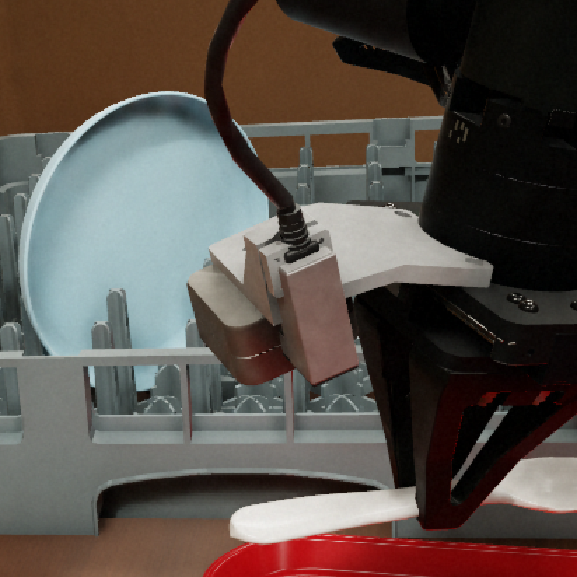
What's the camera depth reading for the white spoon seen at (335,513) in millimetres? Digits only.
456
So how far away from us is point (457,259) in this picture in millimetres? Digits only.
414
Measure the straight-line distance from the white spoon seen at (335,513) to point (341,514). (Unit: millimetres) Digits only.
2
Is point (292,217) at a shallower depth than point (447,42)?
Yes
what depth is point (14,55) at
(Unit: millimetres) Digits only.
1257
